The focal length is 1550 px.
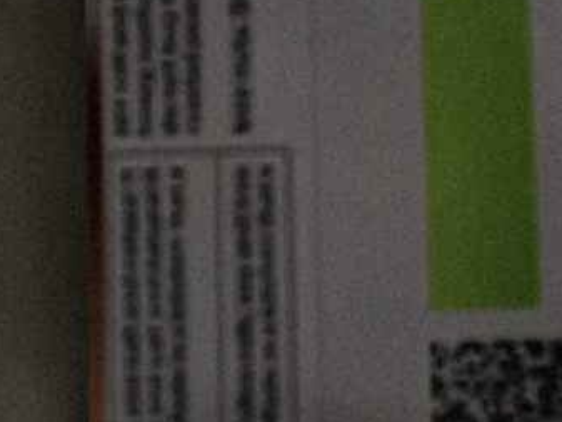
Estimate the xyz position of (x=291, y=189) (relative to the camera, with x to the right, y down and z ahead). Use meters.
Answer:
(0.001, -0.003, 0.201)

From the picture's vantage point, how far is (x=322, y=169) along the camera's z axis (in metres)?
0.201

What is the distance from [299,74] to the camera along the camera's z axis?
0.665 feet

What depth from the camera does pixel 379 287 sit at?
0.198 meters

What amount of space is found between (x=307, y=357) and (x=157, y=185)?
3.0 centimetres

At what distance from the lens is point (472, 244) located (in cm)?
19.8

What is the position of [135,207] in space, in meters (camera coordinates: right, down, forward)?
(-0.019, 0.000, 0.202)

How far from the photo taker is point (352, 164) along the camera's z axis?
201mm

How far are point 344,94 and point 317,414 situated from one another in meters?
0.042

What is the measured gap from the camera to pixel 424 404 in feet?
0.642

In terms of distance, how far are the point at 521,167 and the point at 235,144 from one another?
0.037m

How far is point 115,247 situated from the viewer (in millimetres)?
201

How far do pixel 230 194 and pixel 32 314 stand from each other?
0.121 ft

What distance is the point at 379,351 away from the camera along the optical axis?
0.197 metres

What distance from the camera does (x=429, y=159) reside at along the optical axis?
200 mm

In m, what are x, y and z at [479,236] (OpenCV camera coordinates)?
(0.026, 0.003, 0.198)
